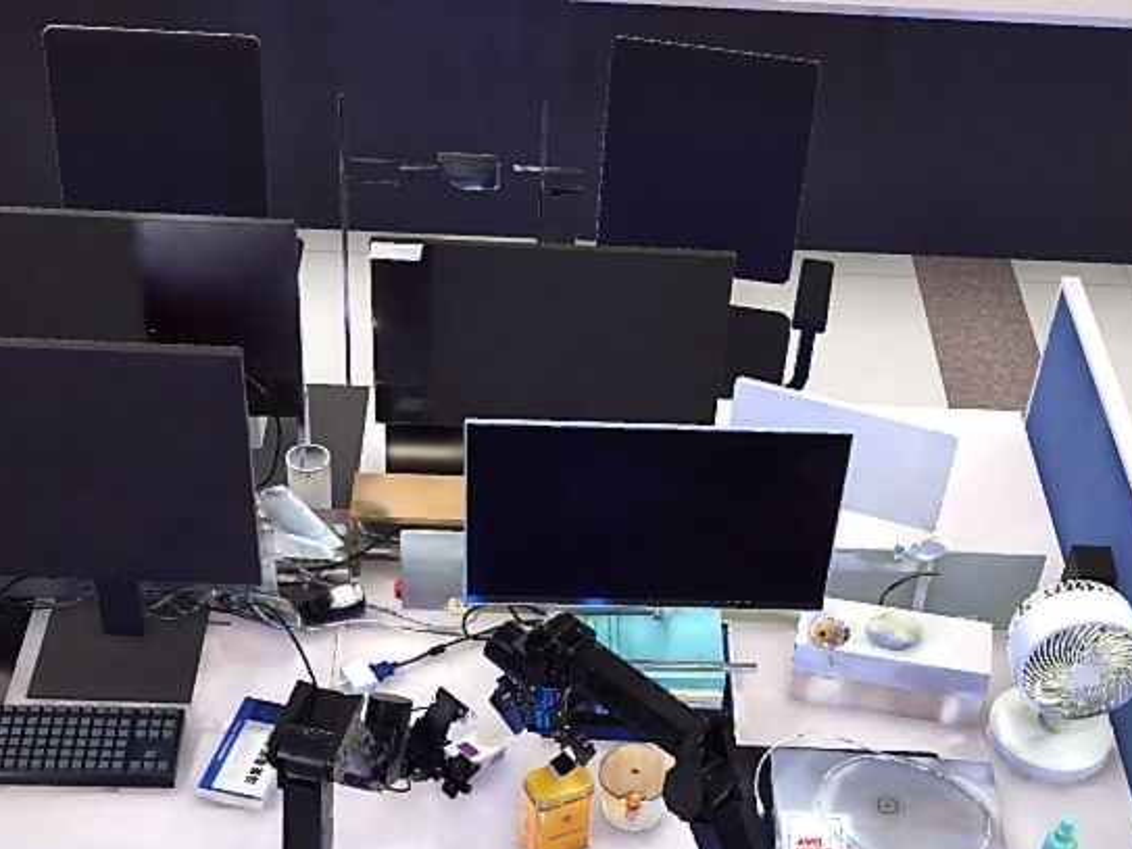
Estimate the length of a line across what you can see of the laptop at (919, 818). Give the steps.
Physical span: about 33.1 cm
Opposite edges: (773, 809), (1002, 824)
Span in pixels = sqrt((1002 - 773)^2 + (824 - 809)^2) = 229 px
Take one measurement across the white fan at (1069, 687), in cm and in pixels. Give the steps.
Physical span: about 30.0 cm
Opposite edges: (1048, 781), (1094, 583)
Span in pixels = sqrt((1094 - 1048)^2 + (781 - 583)^2) = 203 px
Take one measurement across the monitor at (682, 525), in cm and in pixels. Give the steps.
Physical span: about 52.9 cm
Opposite edges: (465, 519), (837, 530)
Span in pixels = sqrt((837 - 465)^2 + (530 - 519)^2) = 372 px
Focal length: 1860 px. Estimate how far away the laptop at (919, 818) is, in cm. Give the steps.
Depth = focal length * physical span / span in pixels = 1860 * 33.1 / 229 = 268.8 cm
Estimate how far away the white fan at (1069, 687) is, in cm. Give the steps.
Depth = focal length * physical span / span in pixels = 1860 * 30.0 / 203 = 274.9 cm
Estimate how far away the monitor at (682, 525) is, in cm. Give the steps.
Depth = focal length * physical span / span in pixels = 1860 * 52.9 / 372 = 264.5 cm
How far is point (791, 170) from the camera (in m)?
3.948
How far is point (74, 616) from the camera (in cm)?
290.1
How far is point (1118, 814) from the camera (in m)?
2.731
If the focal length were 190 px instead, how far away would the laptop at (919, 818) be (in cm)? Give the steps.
Depth = focal length * physical span / span in pixels = 190 * 33.1 / 229 = 27.5 cm
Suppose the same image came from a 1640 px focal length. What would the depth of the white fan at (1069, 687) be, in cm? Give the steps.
Depth = focal length * physical span / span in pixels = 1640 * 30.0 / 203 = 242.4 cm
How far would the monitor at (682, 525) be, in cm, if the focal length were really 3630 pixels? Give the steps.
Depth = focal length * physical span / span in pixels = 3630 * 52.9 / 372 = 516.2 cm
